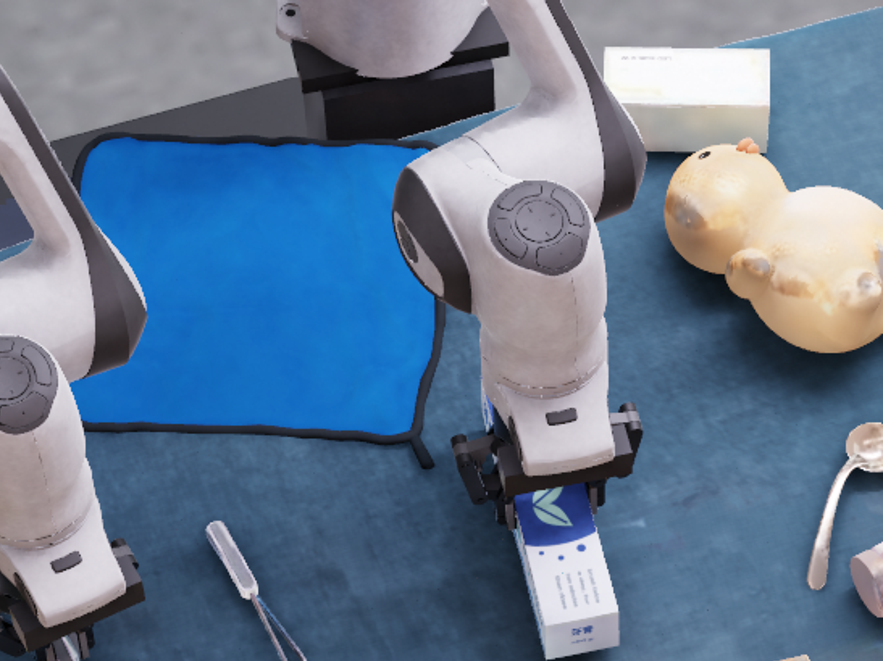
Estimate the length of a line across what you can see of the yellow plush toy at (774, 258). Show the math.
Actual size: about 9.9 cm
Opposite edges: (752, 303), (812, 187)
Size in pixels = sqrt((812 - 752)^2 + (303 - 187)^2) = 131 px
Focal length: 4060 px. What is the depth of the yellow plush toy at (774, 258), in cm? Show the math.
Distance = focal length * actual size / size in pixels = 4060 * 9.9 / 131 = 306.8 cm
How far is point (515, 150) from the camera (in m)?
2.774
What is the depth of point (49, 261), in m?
2.771
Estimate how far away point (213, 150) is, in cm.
324.3
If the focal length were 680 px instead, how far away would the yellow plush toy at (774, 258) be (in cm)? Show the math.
Distance = focal length * actual size / size in pixels = 680 * 9.9 / 131 = 51.4 cm
